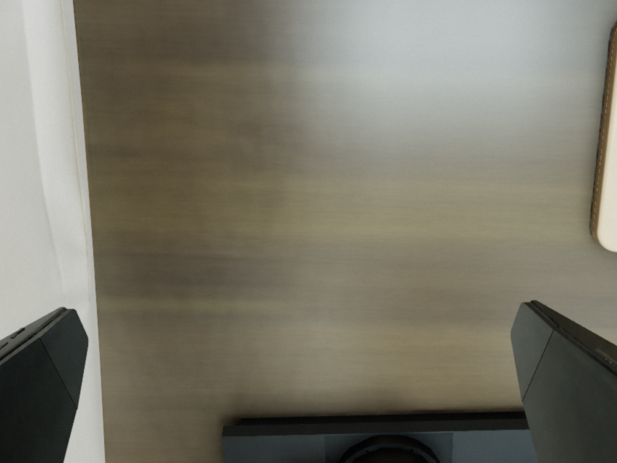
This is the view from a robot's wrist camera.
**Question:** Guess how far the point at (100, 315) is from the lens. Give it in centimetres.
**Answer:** 48.6

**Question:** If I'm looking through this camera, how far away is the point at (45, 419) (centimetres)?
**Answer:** 13.1

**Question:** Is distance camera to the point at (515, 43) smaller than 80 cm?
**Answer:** Yes

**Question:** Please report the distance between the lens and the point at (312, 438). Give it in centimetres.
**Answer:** 49.0

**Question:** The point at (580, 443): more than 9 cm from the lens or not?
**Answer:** Yes

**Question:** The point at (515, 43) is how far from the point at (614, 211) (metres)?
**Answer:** 0.111

